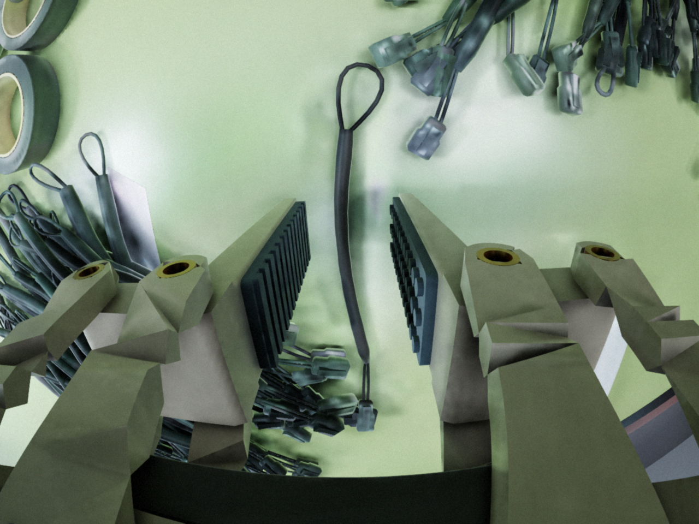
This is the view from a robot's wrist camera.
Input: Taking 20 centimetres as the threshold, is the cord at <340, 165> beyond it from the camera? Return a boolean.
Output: false
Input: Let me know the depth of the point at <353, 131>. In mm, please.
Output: 111
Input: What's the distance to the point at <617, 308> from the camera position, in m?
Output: 0.030
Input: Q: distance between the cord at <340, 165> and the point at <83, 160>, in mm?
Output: 112
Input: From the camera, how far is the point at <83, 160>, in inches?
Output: 4.3
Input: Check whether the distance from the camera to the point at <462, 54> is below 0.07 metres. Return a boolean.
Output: false
